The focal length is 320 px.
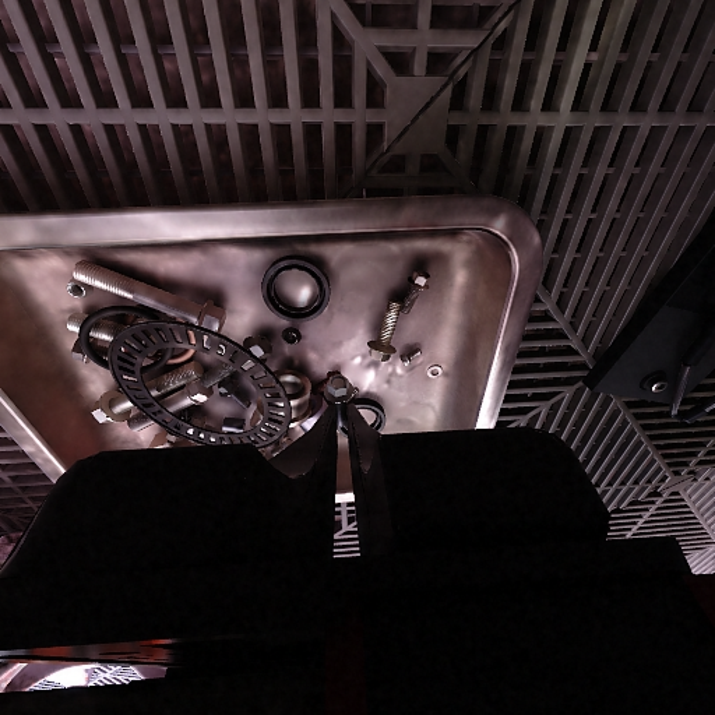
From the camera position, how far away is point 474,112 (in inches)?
5.26

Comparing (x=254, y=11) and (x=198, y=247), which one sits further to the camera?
(x=198, y=247)

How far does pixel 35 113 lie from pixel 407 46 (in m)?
0.144

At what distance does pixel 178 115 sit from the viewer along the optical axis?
0.417 ft

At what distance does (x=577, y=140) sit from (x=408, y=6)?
0.294 feet

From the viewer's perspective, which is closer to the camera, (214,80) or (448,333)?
(214,80)

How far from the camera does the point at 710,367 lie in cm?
21.2

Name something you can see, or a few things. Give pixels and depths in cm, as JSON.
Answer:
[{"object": "black slotted ring", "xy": [113, 362], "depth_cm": 16.1}, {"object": "oil seal", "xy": [270, 282], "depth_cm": 16.2}, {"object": "small bolt", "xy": [421, 284], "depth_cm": 16.0}, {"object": "long flange bolt", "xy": [108, 404], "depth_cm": 18.4}]

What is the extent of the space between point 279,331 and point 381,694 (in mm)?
170

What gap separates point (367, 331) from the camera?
18.6cm

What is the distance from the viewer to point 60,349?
175 millimetres

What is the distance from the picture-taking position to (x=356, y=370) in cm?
20.1

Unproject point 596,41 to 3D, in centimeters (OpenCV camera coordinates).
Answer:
(10.2, -13.4, 13.7)

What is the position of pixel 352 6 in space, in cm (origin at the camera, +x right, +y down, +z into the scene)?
(-0.2, -13.7, 12.6)

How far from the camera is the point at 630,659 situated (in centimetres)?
2.3

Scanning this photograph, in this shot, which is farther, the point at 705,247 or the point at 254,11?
the point at 705,247

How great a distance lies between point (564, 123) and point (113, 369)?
0.783ft

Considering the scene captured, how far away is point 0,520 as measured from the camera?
263 millimetres
